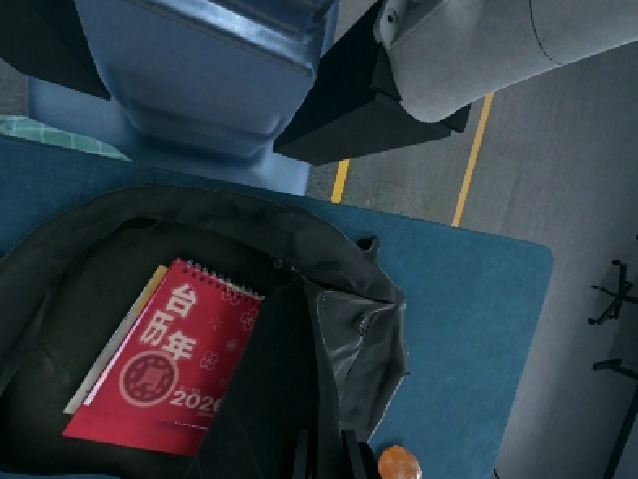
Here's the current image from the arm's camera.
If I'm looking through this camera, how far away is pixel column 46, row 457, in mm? 214
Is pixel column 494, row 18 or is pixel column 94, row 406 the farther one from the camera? pixel column 494, row 18
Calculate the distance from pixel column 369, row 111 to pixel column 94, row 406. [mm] 436
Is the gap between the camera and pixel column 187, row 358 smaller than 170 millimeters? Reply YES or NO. NO
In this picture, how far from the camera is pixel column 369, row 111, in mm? 372
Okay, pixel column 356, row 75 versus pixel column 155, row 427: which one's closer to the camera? pixel column 155, row 427
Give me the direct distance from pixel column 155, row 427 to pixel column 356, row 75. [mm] 484
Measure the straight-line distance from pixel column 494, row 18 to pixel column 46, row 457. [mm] 546
